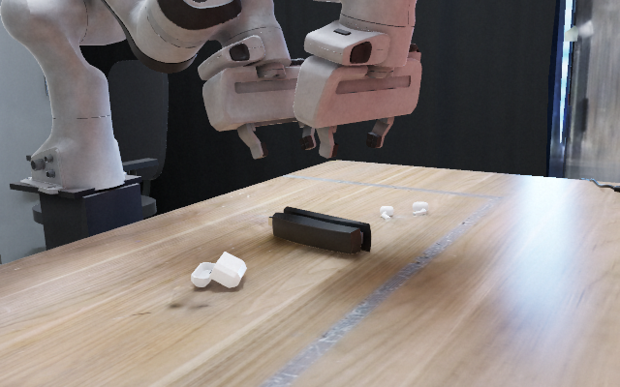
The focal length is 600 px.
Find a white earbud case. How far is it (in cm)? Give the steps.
Position in the image: (232, 274)
Opposite edges: (196, 268), (246, 270)
Size in the image = √((246 - 196)² + (270 - 268)²) = 50 px
Real size ≈ 5.8 cm
Distance = focal length × real size / size in the image = 600 × 5.8 / 50 = 69.6 cm
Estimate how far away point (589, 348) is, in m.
0.519
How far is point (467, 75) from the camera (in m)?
2.406
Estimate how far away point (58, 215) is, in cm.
119.9
